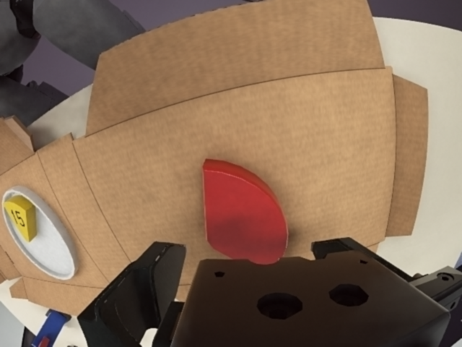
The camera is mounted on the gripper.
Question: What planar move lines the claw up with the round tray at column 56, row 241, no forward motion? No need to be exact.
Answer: 0.18 m left / 0.03 m down.

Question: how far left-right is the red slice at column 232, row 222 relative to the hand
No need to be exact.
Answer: 0.01 m left.

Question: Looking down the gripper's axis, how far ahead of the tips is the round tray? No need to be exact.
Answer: 0.04 m.

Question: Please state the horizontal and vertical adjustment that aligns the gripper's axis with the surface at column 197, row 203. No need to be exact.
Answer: 0.03 m left / 0.02 m up.

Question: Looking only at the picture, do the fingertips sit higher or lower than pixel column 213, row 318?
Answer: Higher.

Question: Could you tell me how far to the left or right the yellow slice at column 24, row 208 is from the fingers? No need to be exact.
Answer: 0.19 m left.

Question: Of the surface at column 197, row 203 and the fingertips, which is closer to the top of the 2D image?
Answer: The surface at column 197, row 203.

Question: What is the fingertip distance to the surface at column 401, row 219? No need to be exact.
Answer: 0.13 m.

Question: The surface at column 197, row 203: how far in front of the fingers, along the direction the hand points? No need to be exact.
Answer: 0.02 m.

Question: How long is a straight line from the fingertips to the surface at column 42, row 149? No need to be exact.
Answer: 0.17 m.

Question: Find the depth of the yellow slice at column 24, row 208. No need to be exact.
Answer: 0.12 m.

